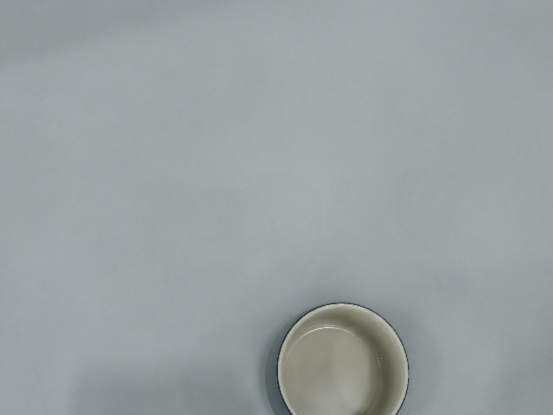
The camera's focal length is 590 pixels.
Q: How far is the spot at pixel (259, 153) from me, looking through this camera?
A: 495 millimeters
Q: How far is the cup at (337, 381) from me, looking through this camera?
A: 432 millimeters
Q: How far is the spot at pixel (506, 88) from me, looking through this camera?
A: 520 millimeters
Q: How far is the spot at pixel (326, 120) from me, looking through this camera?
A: 506 millimeters
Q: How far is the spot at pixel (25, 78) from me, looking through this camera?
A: 514 millimeters
